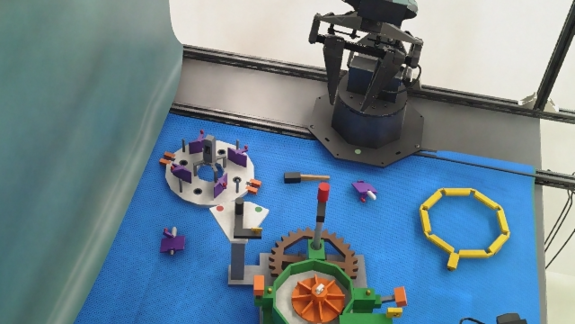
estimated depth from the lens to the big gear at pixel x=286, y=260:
116 centimetres.
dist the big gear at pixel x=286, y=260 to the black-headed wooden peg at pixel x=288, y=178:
18 centimetres.
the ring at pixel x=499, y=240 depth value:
123 centimetres.
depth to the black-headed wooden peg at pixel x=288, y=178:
130 centimetres.
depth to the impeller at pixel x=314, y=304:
108 centimetres.
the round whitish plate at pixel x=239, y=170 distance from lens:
131 centimetres.
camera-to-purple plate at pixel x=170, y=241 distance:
120 centimetres.
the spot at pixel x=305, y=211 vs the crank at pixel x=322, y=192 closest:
The crank at pixel x=322, y=192.
